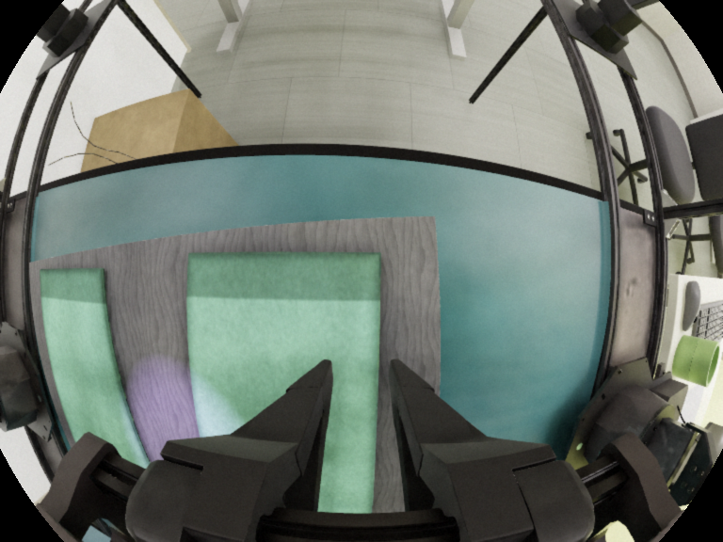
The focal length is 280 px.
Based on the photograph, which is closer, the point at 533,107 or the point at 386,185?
the point at 386,185

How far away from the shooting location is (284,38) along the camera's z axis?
3.070ft

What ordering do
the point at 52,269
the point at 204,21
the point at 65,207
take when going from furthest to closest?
the point at 204,21
the point at 65,207
the point at 52,269

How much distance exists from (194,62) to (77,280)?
143.0cm

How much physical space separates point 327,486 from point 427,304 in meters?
0.134

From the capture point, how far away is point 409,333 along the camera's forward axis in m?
0.145

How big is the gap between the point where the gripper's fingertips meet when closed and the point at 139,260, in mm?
149

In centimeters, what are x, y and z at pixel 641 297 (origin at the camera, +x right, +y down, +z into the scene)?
(43.1, 4.1, 27.0)

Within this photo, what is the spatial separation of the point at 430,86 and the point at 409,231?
116.8 cm

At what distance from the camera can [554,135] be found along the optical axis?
1020mm

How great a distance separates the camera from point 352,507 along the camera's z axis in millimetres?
141

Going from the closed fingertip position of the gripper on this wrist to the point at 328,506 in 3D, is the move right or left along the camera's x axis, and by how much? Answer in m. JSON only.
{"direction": "left", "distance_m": 0.023}

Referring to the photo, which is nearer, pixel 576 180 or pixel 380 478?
pixel 380 478

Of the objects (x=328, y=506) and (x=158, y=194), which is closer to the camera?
(x=328, y=506)

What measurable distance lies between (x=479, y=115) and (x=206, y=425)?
1.304 metres

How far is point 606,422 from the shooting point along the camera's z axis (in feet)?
0.696

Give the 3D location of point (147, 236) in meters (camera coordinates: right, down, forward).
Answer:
(-0.224, -0.036, 0.228)

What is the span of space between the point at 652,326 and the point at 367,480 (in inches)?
19.51

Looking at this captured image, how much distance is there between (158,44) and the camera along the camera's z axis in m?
0.537

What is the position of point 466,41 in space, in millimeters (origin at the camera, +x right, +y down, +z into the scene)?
(526, -1150, 986)

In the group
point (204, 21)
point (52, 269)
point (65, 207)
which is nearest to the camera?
point (52, 269)

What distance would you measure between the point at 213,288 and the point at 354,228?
0.271 feet

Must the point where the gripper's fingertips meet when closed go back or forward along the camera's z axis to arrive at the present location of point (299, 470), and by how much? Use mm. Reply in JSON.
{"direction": "back", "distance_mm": 60}

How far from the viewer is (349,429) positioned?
0.459 ft

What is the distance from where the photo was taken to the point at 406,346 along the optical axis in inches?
5.72

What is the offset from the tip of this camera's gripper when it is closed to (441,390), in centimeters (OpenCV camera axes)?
(8.0, 7.3, 13.1)

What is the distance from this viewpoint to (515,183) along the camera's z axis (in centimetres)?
24.9
